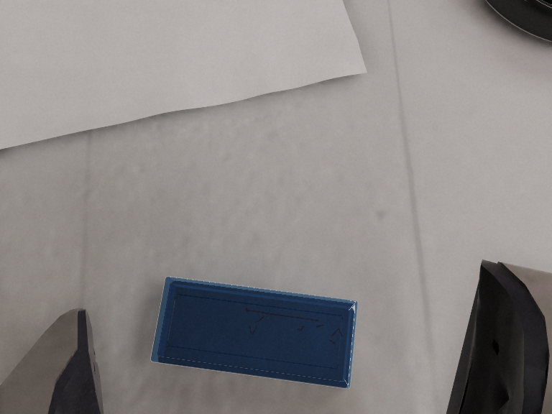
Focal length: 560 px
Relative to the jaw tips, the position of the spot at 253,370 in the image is lower.
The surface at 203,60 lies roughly 8.5 centimeters from the fingertips.
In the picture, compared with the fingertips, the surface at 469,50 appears higher.
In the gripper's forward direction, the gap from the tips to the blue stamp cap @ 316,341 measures 1.0 centimeters.
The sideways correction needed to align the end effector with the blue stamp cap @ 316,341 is 1.1 centimeters right.
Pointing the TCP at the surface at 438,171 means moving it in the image up.
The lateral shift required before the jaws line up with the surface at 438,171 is 4.6 centimeters right.
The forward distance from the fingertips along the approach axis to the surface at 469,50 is 7.6 centimeters.
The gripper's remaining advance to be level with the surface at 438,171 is 4.9 centimeters.
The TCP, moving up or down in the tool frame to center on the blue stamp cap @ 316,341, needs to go 1.5 centimeters down.
